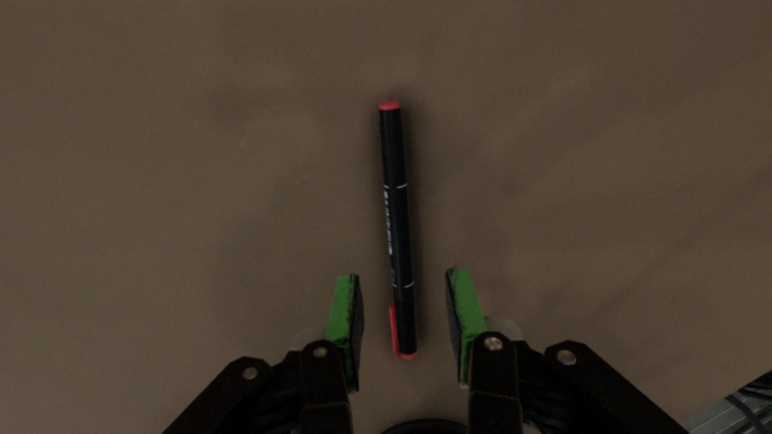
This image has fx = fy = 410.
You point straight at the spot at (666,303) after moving 13.8 cm right and 3.5 cm down.
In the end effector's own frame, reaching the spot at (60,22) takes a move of 13.2 cm left, 9.7 cm up and 3.9 cm forward.
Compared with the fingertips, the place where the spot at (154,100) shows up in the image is higher.
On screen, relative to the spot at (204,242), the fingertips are lower.
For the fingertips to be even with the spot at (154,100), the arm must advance 3.9 cm.
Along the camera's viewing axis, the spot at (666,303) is 21.1 cm out.
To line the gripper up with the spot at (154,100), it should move 10.3 cm left and 6.8 cm up.
